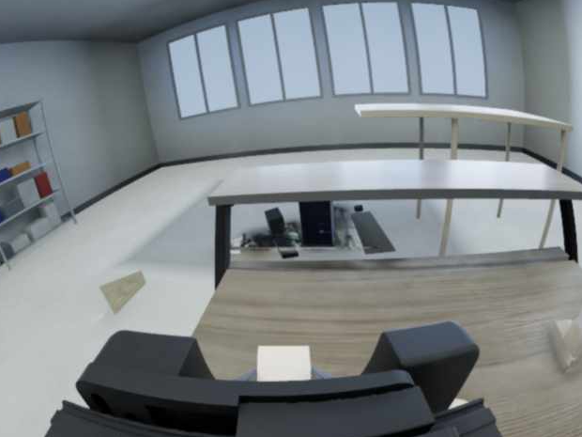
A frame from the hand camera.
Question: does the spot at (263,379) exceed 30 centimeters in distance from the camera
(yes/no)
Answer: No

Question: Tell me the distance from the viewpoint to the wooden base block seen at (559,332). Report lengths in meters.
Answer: Roughly 0.185 meters

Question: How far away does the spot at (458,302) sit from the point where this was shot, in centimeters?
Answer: Roughly 30.0 centimeters

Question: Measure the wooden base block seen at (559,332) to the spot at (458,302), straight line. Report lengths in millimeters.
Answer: Roughly 147 millimeters

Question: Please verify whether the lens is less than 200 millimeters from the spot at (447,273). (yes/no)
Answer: No

